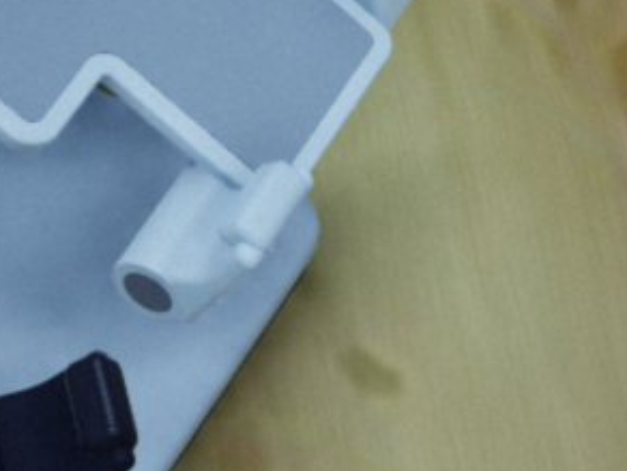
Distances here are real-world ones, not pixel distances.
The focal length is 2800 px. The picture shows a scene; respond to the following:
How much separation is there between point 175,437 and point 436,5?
99 mm

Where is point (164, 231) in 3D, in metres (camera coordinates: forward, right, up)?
(0.336, -0.018, 0.001)

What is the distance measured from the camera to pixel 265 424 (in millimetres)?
404

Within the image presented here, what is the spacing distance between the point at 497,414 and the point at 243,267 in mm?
96

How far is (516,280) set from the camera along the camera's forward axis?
0.42 meters

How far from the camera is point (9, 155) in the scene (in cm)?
41.8

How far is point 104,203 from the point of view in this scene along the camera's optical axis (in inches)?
16.33

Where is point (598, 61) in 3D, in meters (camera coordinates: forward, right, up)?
(0.452, 0.046, 0.028)

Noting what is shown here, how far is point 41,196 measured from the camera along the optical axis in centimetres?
41.4

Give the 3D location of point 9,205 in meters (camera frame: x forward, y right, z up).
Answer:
(0.413, -0.045, 0.004)

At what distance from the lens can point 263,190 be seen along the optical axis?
324 millimetres

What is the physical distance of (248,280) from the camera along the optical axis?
1.341ft

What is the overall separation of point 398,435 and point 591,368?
3.2cm

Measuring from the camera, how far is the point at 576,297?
0.42 meters

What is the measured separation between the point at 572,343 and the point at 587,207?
2.6cm

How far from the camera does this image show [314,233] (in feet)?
1.36

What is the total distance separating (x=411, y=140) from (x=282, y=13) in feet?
0.29
